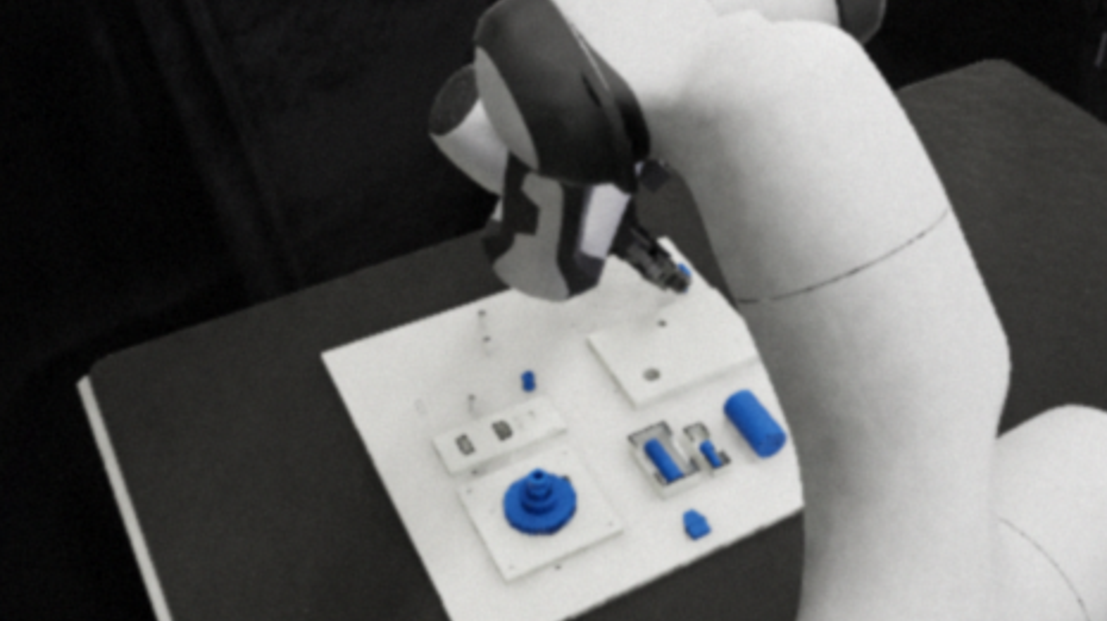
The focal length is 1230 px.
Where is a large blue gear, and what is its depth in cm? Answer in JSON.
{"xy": [543, 515], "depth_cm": 103.0}
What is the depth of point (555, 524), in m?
1.026
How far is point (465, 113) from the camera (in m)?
0.986
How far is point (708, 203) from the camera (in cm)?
54.7
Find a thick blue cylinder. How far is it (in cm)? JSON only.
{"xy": [760, 419], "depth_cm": 110.6}
